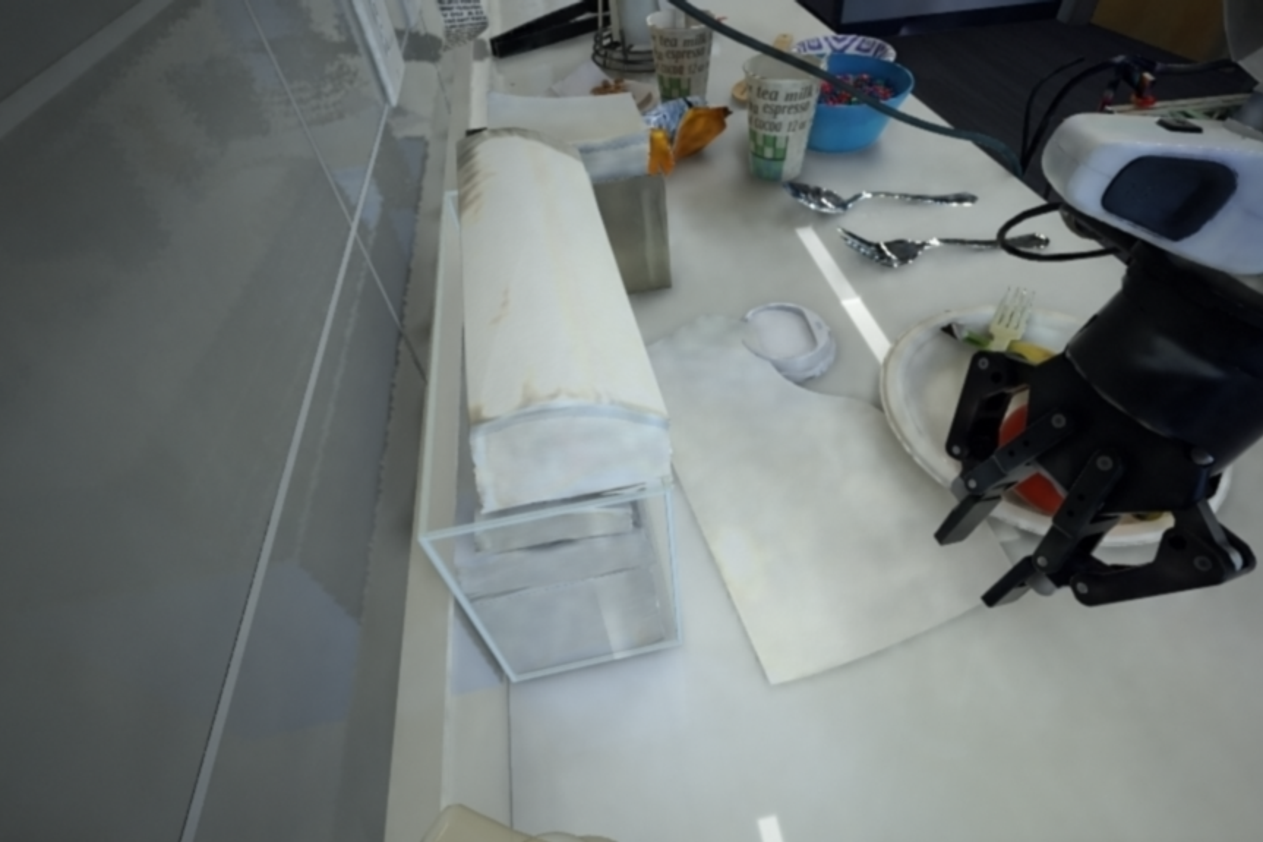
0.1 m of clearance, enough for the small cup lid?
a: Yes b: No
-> a
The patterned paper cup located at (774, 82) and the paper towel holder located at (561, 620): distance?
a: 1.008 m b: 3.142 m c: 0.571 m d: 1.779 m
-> c
